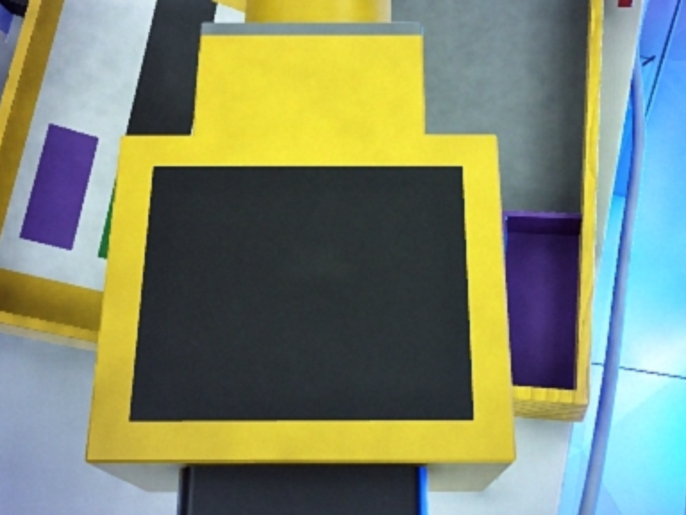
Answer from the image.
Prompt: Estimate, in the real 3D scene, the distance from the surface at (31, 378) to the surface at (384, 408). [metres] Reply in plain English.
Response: Estimated: 0.19 meters.

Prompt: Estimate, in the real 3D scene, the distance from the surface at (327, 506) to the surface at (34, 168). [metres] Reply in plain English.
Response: Estimated: 0.15 meters.

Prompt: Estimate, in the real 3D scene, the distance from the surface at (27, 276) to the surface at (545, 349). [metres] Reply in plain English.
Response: Estimated: 0.13 meters.

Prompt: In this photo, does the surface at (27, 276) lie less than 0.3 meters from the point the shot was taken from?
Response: yes

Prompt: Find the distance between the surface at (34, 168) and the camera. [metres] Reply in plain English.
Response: Somewhere near 0.21 meters.

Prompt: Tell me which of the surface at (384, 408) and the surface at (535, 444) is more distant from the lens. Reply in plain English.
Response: I'd go with the surface at (535, 444).

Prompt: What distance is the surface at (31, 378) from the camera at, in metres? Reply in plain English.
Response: About 0.26 meters from the camera.

